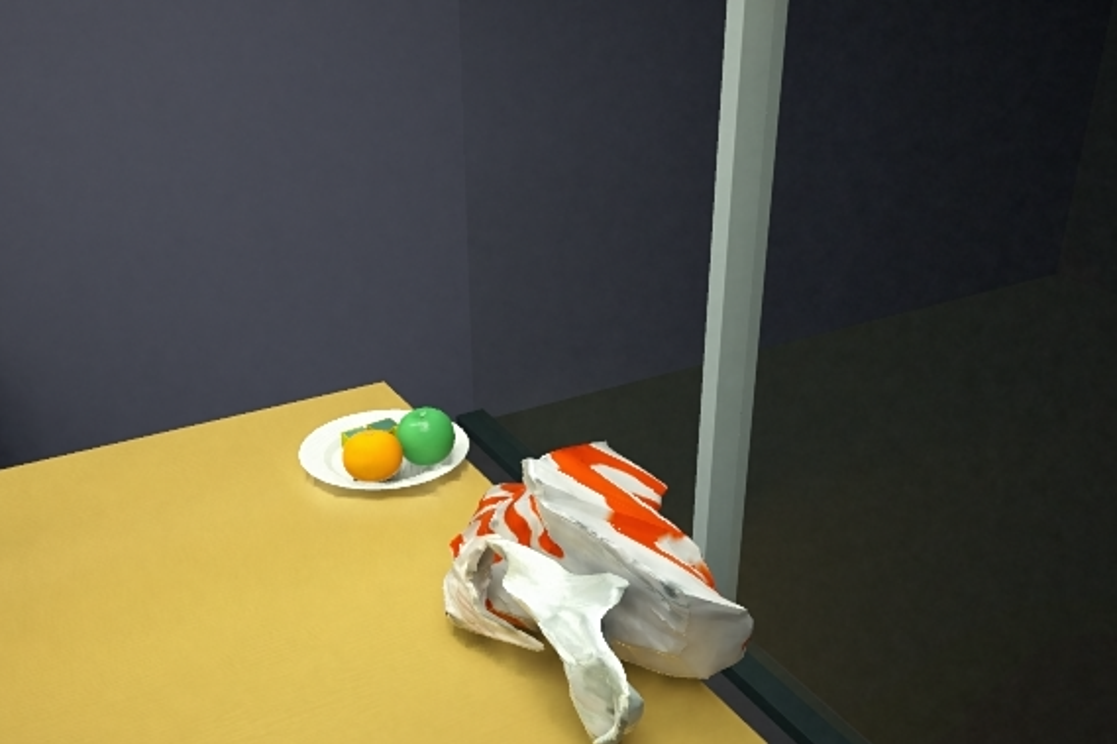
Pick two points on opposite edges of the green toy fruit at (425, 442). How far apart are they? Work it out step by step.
True size: about 7.7 cm
Edge pixels: (425, 408), (425, 467)
Size in pixels = 467 - 408 = 59 px
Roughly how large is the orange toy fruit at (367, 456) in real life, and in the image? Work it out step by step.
True size: about 7.5 cm
Edge pixels: (342, 456), (401, 456)
Size in pixels = 401 - 342 = 59 px
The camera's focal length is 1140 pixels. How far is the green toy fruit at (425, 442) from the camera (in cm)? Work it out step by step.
Distance = focal length * true size / size in pixels = 1140 * 7.7 / 59 = 148.8 cm
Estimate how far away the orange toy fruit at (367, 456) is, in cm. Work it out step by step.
Distance = focal length * true size / size in pixels = 1140 * 7.5 / 59 = 144.9 cm
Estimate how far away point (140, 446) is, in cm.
157.3
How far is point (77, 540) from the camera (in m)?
1.359
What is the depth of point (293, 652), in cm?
116.2
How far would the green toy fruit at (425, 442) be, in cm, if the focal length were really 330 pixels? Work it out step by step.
Distance = focal length * true size / size in pixels = 330 * 7.7 / 59 = 43.1 cm
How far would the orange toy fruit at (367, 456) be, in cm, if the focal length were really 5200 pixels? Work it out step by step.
Distance = focal length * true size / size in pixels = 5200 * 7.5 / 59 = 661.0 cm
